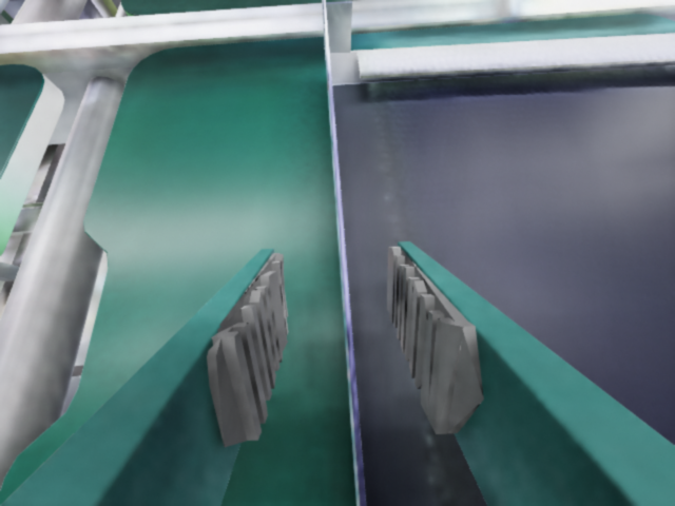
approach-axis distance from the fingertips to the spot at pixel [294, 60] ... 18.1 centimeters
the spot at pixel [294, 60] sideways distance from gripper ... 3.2 centimeters to the left
horizontal and vertical TCP correction for the spot at pixel [44, 439] ... 13.8 centimeters to the left, 8.6 centimeters down
fingertip plane to the spot at pixel [44, 439] ... 1.1 centimeters
the spot at pixel [294, 60] offset above or below gripper aim (wrist camera) ... 12.2 centimeters up
